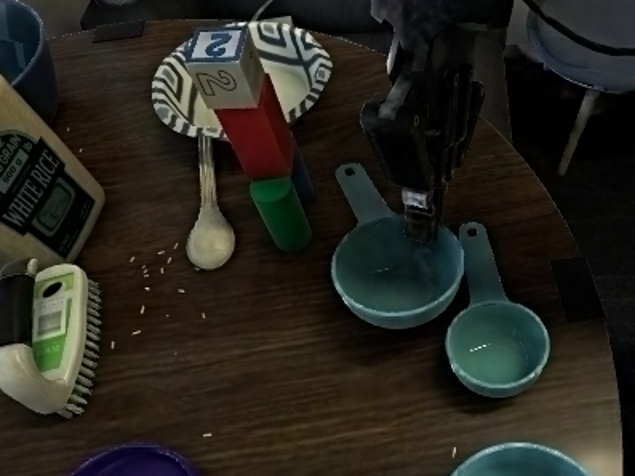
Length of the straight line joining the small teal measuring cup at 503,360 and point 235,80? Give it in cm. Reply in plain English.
They're about 22.8 centimetres apart.
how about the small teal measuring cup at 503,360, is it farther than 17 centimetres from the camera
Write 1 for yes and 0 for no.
1
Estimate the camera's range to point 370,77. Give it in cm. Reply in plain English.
49.4 centimetres from the camera.
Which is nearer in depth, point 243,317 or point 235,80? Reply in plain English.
Point 235,80 is closer to the camera.
